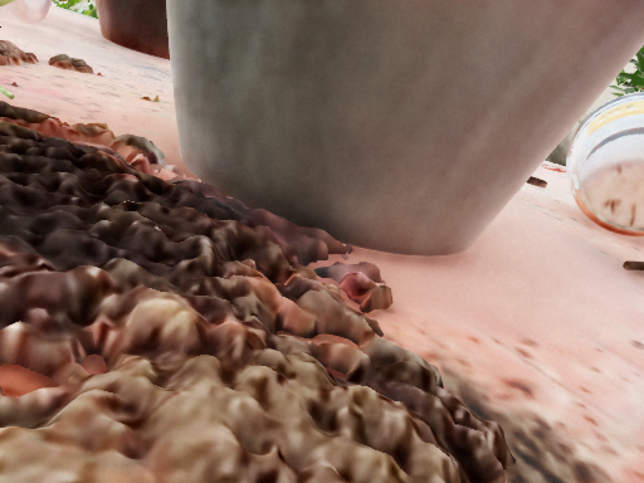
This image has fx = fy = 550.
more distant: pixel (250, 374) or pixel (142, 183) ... Pixel (142, 183)
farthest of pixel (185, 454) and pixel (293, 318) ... Pixel (293, 318)
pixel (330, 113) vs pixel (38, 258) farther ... Pixel (330, 113)
